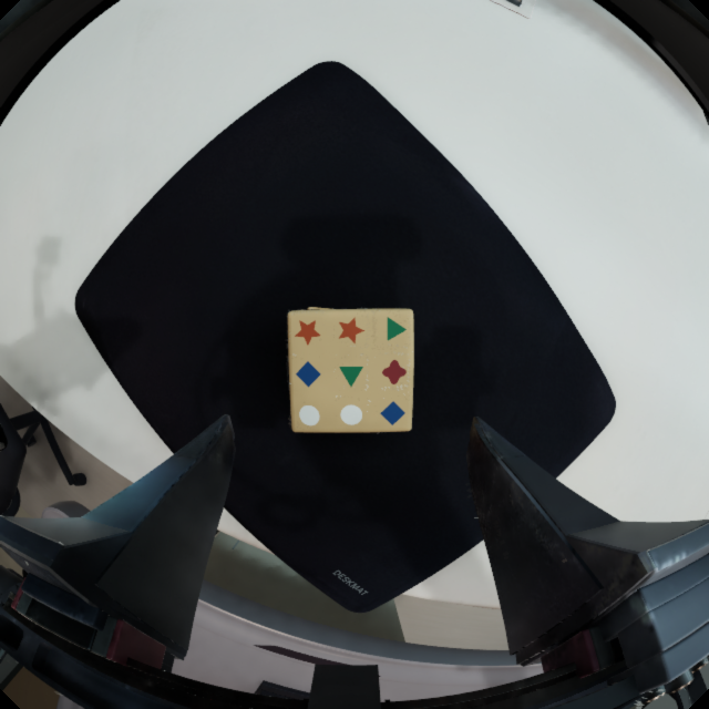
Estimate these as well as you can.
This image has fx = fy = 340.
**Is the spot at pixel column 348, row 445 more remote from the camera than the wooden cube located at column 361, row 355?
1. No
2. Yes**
2. Yes

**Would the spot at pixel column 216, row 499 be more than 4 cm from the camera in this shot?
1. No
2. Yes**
2. Yes

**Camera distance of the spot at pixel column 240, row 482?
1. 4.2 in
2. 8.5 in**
2. 8.5 in

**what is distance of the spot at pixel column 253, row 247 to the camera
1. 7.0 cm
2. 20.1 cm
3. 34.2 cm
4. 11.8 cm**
2. 20.1 cm

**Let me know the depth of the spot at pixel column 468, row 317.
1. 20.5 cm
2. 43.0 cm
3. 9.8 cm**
1. 20.5 cm

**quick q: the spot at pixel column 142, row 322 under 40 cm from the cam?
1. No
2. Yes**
2. Yes

